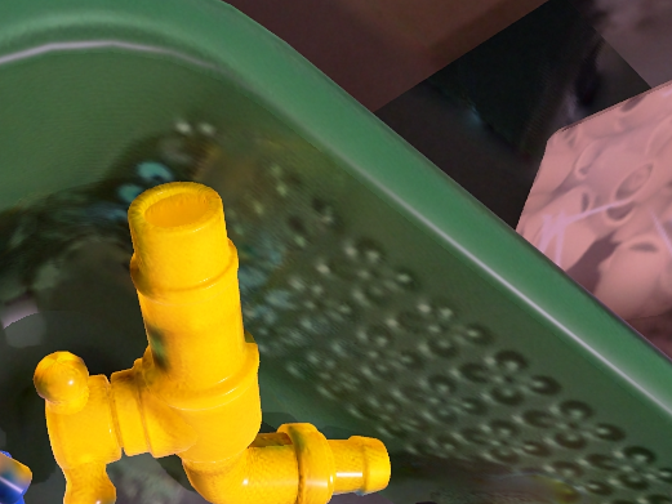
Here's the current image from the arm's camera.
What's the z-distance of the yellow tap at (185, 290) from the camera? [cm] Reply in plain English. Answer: That's 15.3 cm.
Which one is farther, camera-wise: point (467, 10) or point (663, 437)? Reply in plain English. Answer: Point (467, 10) is further.
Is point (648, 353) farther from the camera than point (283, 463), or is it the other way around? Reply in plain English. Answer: Farther: point (283, 463)
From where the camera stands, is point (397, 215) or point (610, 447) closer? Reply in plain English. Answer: I'd say point (397, 215).
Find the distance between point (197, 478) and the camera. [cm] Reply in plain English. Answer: Its depth is about 19.4 cm.
